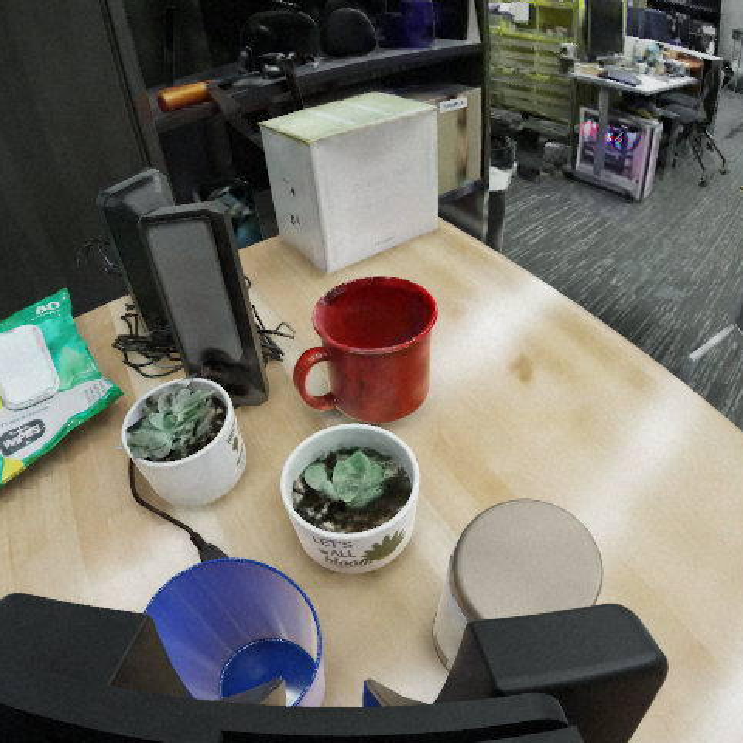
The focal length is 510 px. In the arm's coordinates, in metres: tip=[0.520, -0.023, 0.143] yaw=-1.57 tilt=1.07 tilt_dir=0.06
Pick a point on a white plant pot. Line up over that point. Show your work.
White plant pot: at (335, 474)
Going straight down, the gripper lands at: (353, 731)
Gap right in the image ≈ -0.006 m
Gap up in the image ≈ 0.141 m
Image right, in the arm's axes = (cos(yaw), sin(yaw)) = (cos(-1.57), sin(-1.57)) = (0.001, -1.000)
Image up, in the arm's axes = (-sin(yaw), cos(yaw)) = (1.000, 0.001)
Move = gap right × image right + gap up × image up = -0.006 × (0.001, -1.000) + 0.141 × (1.000, 0.001) = (0.141, 0.006) m
Goal = tip + move = (0.520, -0.023) + (0.141, 0.006) = (0.661, -0.017) m
Distance to move = √(0.141² + 0.006²) = 0.141 m
Already lined up (within 0.02 m)? 0.141 ≥ 0.02, so no
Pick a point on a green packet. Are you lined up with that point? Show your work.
Green packet: at (44, 393)
Going straight down, the gripper lands at: (353, 731)
Gap right in the image ≈ -0.277 m
Gap up in the image ≈ 0.254 m
Image right, in the arm's axes = (cos(yaw), sin(yaw)) = (cos(-1.57), sin(-1.57)) = (0.001, -1.000)
Image up, in the arm's axes = (-sin(yaw), cos(yaw)) = (1.000, 0.001)
Move = gap right × image right + gap up × image up = -0.277 × (0.001, -1.000) + 0.254 × (1.000, 0.001) = (0.254, 0.277) m
Goal = tip + move = (0.520, -0.023) + (0.254, 0.277) = (0.774, 0.254) m
Distance to move = √(0.254² + 0.277²) = 0.376 m
Lined up (within 0.02 m)? 0.376 ≥ 0.02, so no
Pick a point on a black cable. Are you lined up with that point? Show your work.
Black cable: at (208, 553)
Going straight down, the gripper lands at: (353, 731)
Gap right in the image ≈ -0.093 m
Gap up in the image ≈ 0.111 m
Image right, in the arm's axes = (cos(yaw), sin(yaw)) = (cos(-1.57), sin(-1.57)) = (0.001, -1.000)
Image up, in the arm's axes = (-sin(yaw), cos(yaw)) = (1.000, 0.001)
Move = gap right × image right + gap up × image up = -0.093 × (0.001, -1.000) + 0.111 × (1.000, 0.001) = (0.111, 0.093) m
Goal = tip + move = (0.520, -0.023) + (0.111, 0.093) = (0.631, 0.070) m
Distance to move = √(0.111² + 0.093²) = 0.145 m
Lined up (within 0.02 m)? 0.145 ≥ 0.02, so no
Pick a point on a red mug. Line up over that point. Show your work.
Red mug: at (378, 375)
Going straight down, the gripper lands at: (353, 731)
Gap right in the image ≈ 0.024 m
Gap up in the image ≈ 0.217 m
Image right, in the arm's axes = (cos(yaw), sin(yaw)) = (cos(-1.57), sin(-1.57)) = (0.001, -1.000)
Image up, in the arm's axes = (-sin(yaw), cos(yaw)) = (1.000, 0.001)
Move = gap right × image right + gap up × image up = 0.024 × (0.001, -1.000) + 0.217 × (1.000, 0.001) = (0.217, -0.024) m
Goal = tip + move = (0.520, -0.023) + (0.217, -0.024) = (0.737, -0.047) m
Distance to move = √(0.217² + (-0.024)²) = 0.218 m
Already lined up (within 0.02 m)? 0.218 ≥ 0.02, so no
